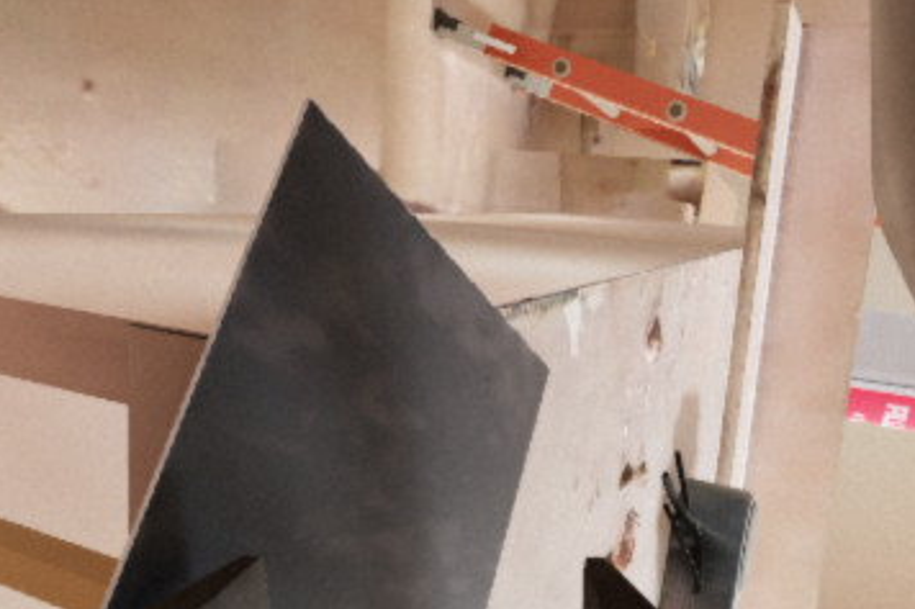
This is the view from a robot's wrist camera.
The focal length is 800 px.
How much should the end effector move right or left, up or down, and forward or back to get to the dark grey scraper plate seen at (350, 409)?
1.6 cm to the left, 1.2 cm up and 3.4 cm forward in the gripper frame.

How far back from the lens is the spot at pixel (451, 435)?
The spot at pixel (451, 435) sits about 17.9 cm away.

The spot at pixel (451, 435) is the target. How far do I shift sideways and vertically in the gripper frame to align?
The alignment correction needed for the spot at pixel (451, 435) in the end effector's frame is 0.2 cm to the left and 1.0 cm down.

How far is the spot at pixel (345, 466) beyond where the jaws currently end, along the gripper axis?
Estimated 3.1 cm.

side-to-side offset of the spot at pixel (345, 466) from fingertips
Around 1.7 cm to the left.

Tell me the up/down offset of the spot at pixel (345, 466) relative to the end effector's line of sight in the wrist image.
Jog 0.2 cm up.

